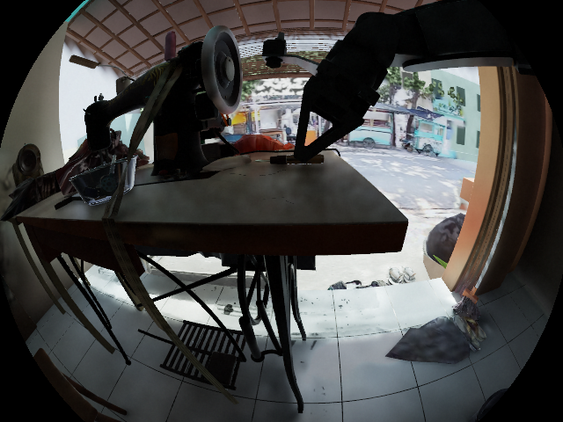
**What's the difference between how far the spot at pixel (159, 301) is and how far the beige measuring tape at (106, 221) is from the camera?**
Approximately 788 mm

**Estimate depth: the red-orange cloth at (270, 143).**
Approximately 360 mm

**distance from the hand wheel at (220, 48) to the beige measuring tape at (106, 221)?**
Approximately 254 mm

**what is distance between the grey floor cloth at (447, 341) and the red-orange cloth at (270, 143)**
Approximately 1037 mm

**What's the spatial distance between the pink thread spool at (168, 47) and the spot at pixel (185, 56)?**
Approximately 90 mm

